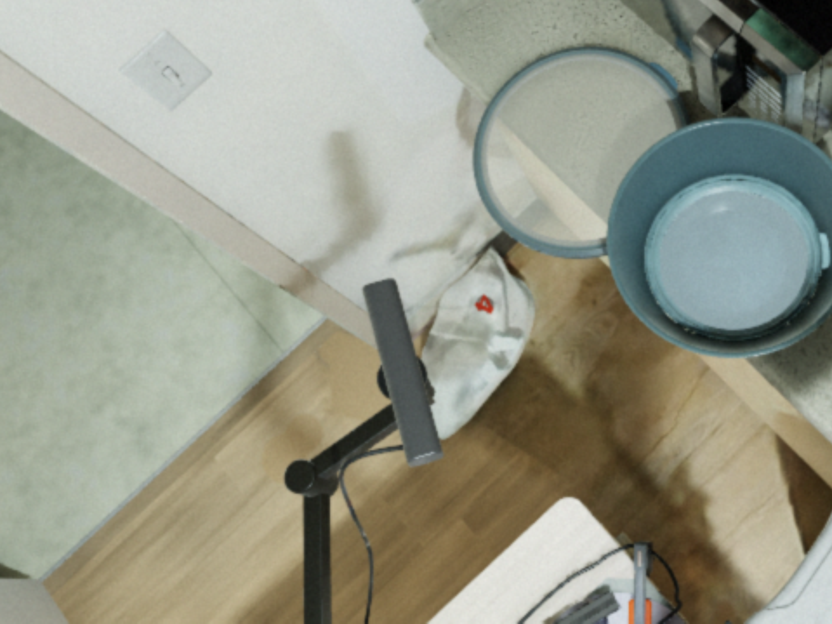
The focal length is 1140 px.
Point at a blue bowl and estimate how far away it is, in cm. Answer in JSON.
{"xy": [732, 139], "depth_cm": 141.5}
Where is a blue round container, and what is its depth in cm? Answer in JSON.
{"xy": [772, 251], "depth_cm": 142.3}
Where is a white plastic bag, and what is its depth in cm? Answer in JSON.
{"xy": [462, 355], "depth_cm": 220.0}
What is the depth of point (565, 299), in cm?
238.4
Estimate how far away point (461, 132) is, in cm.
192.1
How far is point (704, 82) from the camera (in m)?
1.38
